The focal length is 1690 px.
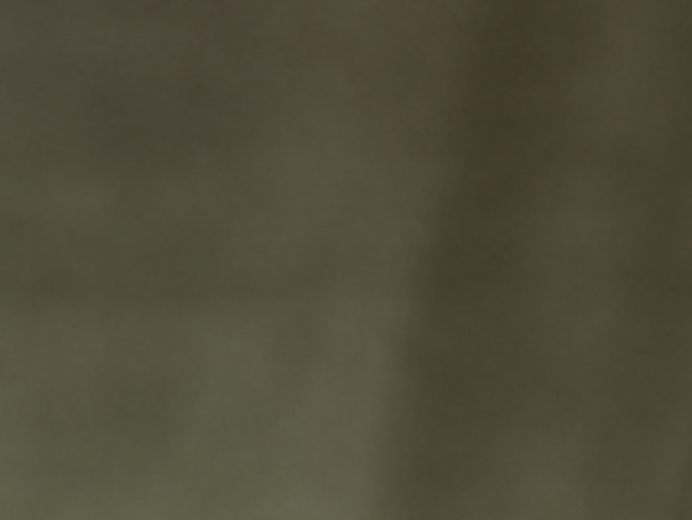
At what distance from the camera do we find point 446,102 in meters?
0.148

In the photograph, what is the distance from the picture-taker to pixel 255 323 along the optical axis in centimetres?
15.4

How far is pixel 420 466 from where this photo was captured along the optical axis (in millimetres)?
161

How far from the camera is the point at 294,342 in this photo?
0.508 ft

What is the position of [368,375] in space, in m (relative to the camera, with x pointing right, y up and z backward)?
(0.002, -0.011, -0.157)

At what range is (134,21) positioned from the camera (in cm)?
14.2

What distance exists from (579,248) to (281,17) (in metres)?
0.035

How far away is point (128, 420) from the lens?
15.6cm

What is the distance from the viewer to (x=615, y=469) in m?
0.163

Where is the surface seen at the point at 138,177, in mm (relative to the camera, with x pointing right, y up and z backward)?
(-18, 7, -147)

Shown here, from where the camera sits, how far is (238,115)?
0.146 m

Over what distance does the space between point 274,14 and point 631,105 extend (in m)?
0.032

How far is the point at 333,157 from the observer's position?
14.9 cm

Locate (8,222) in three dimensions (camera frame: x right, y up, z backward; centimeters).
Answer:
(-3.0, 0.3, -14.8)
